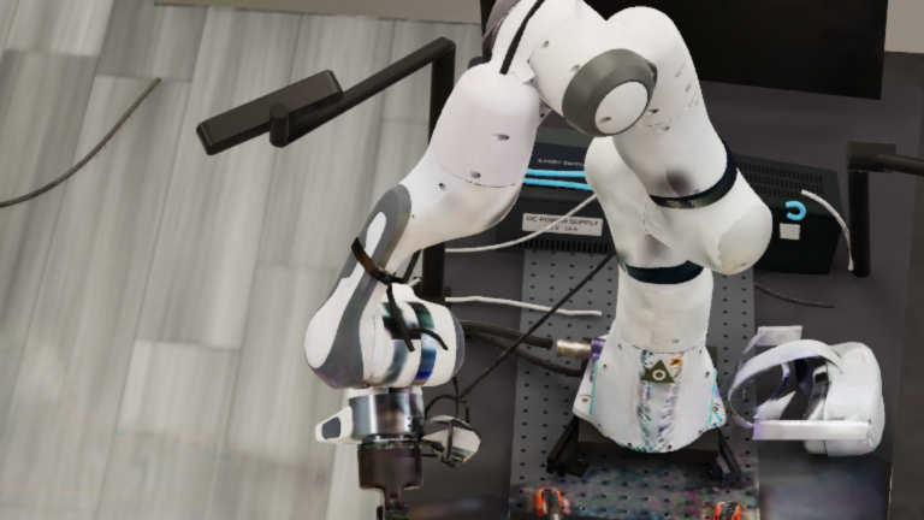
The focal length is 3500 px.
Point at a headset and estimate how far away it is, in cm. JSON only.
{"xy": [848, 378], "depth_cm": 430.0}
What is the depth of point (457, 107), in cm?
377.5
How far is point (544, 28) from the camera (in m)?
3.78
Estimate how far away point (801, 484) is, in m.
4.27
